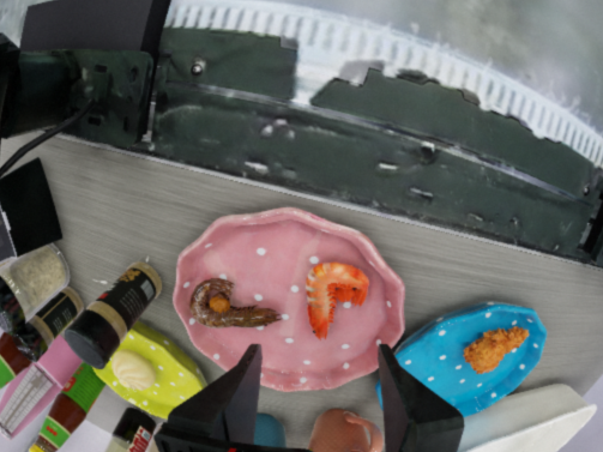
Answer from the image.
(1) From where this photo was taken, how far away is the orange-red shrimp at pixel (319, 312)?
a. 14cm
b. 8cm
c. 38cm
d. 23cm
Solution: d
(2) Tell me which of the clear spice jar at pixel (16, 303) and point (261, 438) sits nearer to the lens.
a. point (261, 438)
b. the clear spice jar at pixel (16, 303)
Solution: b
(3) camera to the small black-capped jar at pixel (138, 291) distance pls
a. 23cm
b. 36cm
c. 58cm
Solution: a
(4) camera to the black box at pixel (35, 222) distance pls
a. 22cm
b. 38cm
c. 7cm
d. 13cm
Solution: a
